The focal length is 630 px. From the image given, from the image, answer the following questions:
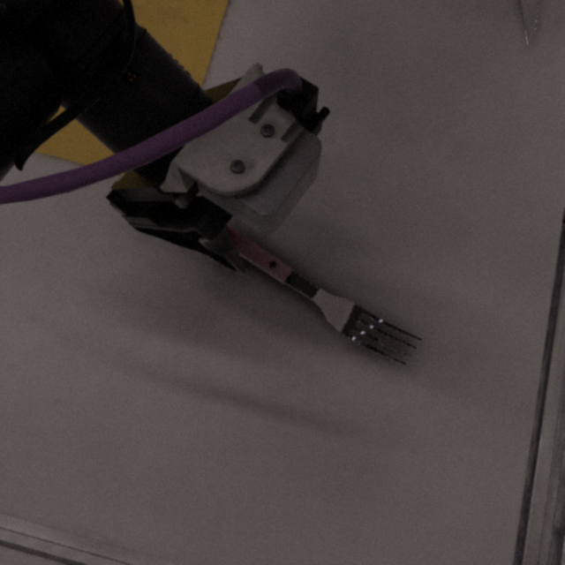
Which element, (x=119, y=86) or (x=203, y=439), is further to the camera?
(x=203, y=439)

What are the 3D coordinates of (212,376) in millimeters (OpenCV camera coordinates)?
(-47, 63, 418)

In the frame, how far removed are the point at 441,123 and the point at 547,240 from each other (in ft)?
0.387

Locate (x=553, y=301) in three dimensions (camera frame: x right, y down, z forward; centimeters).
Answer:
(20.1, 1.4, 46.4)

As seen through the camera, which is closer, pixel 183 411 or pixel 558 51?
pixel 183 411

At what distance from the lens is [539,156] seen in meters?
0.473

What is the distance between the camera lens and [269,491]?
0.399 metres

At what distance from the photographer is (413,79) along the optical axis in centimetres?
48.8

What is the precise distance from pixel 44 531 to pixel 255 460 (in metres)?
0.142

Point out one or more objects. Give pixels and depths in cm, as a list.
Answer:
- pink handled utensil (332,309): 42.9 cm

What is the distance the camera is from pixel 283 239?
447 millimetres

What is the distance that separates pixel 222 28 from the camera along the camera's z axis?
0.495 meters

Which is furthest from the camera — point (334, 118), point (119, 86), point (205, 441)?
point (334, 118)

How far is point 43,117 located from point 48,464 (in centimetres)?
23.1

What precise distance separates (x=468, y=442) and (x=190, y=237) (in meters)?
0.224

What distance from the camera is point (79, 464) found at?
1.311ft

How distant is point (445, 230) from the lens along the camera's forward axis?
453mm

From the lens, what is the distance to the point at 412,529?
0.396 meters
